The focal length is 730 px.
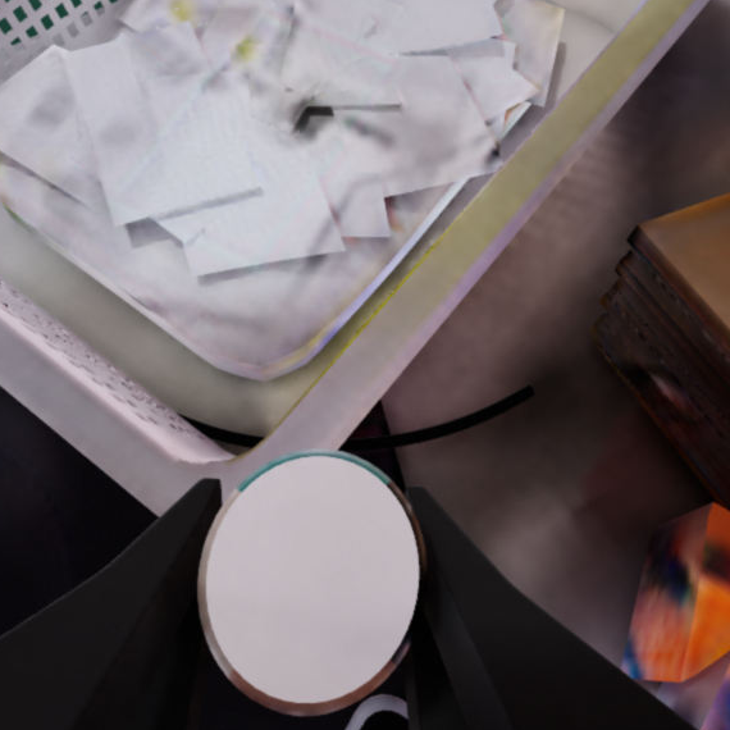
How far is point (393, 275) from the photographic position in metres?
0.361

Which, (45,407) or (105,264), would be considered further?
(105,264)

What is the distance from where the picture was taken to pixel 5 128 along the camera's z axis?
0.341m

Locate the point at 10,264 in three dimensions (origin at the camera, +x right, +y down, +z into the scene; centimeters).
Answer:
(-17.7, -5.0, 35.5)

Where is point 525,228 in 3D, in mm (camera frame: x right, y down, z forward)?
(83, -70, 379)

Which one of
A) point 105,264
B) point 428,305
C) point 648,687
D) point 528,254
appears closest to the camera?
point 428,305

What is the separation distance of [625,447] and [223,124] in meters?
0.240

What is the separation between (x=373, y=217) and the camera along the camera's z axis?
1.087ft

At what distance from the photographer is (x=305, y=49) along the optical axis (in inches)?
13.93

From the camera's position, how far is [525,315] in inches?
14.20

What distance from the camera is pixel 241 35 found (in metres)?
0.369

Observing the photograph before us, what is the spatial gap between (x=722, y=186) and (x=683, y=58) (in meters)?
0.088

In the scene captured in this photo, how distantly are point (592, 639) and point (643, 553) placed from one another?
0.144 ft

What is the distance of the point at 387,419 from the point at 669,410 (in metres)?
0.119

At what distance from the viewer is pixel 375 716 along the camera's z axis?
25.7 cm

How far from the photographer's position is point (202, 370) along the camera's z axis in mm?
338

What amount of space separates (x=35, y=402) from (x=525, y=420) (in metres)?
0.215

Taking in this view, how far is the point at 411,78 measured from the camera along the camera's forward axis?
359mm

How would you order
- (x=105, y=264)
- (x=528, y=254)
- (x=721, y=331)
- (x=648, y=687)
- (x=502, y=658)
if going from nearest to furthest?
(x=502, y=658) < (x=721, y=331) < (x=648, y=687) < (x=105, y=264) < (x=528, y=254)

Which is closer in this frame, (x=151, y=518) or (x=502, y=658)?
(x=502, y=658)

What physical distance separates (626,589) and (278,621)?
0.277 m

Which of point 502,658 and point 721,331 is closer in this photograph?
point 502,658

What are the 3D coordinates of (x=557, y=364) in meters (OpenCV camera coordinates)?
(0.092, 0.000, 0.352)
